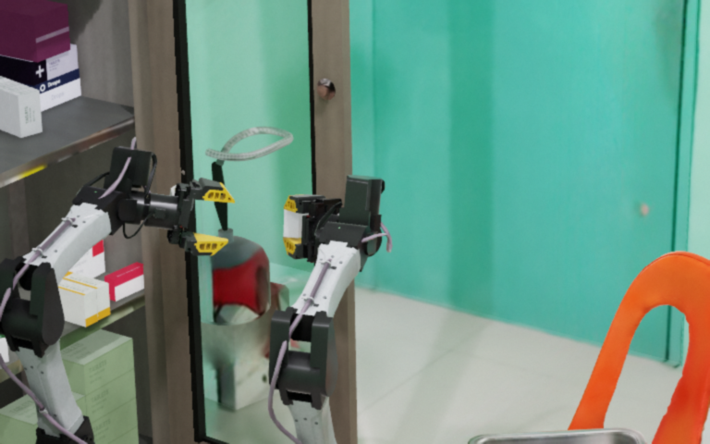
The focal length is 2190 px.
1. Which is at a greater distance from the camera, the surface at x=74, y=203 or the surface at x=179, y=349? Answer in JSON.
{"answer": "surface at x=179, y=349"}
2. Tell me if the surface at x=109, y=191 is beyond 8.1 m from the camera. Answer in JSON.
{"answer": false}
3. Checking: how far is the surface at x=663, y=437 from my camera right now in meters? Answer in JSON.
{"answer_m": 3.67}
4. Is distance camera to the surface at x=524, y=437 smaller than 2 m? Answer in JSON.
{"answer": false}
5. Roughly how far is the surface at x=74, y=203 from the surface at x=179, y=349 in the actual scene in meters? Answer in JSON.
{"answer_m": 0.63}
